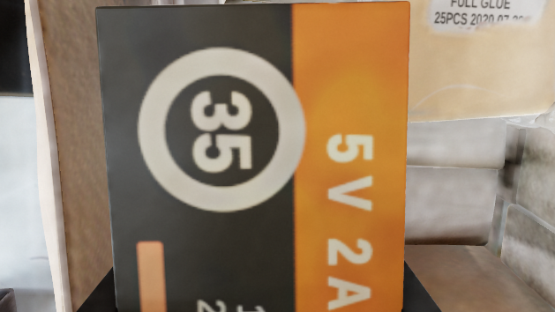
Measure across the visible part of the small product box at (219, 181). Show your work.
Actual span ≈ 7.6 cm
Edges: (106, 181), (405, 181)
Span in pixels = 405 − 106 = 299 px
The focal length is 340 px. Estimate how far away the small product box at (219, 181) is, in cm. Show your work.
Depth = focal length × actual span ÷ span in pixels = 340 × 7.6 ÷ 299 = 8.6 cm
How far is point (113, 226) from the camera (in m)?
0.088
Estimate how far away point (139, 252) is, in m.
0.089
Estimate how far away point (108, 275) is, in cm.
9.9
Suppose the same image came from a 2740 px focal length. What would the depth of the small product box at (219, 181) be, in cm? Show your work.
Depth = focal length × actual span ÷ span in pixels = 2740 × 7.6 ÷ 299 = 69.6 cm
